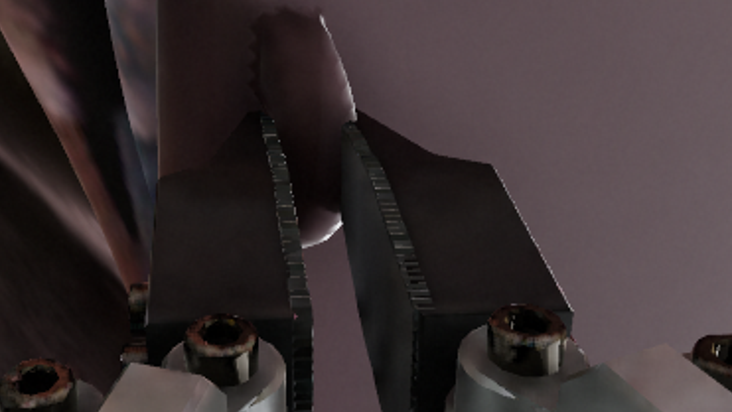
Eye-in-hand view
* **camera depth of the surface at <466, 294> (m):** 0.081
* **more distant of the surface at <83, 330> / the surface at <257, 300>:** surface at <83, 330>
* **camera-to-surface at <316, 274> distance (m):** 0.148
